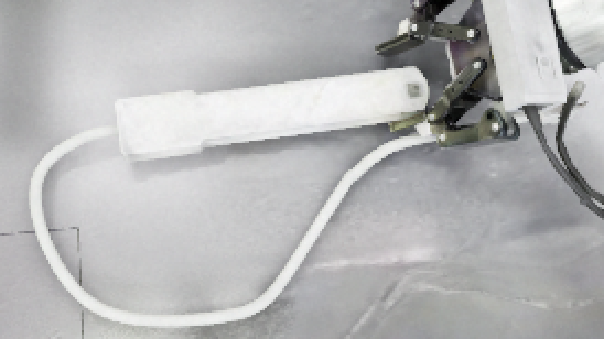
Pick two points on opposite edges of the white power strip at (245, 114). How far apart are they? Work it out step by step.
Physical size ≈ 25.7 cm
Edge pixels: (119, 131), (428, 90)
Size in the image = √((428 − 119)² + (131 − 90)²) = 312 px
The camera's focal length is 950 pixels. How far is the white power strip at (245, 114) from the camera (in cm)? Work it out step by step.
Depth = focal length × physical size ÷ size in the image = 950 × 25.7 ÷ 312 = 78.3 cm
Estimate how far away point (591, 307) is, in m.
0.772
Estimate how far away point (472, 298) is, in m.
0.772
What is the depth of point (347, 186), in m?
0.782
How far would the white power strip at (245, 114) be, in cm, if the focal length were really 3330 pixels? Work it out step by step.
Depth = focal length × physical size ÷ size in the image = 3330 × 25.7 ÷ 312 = 274.3 cm
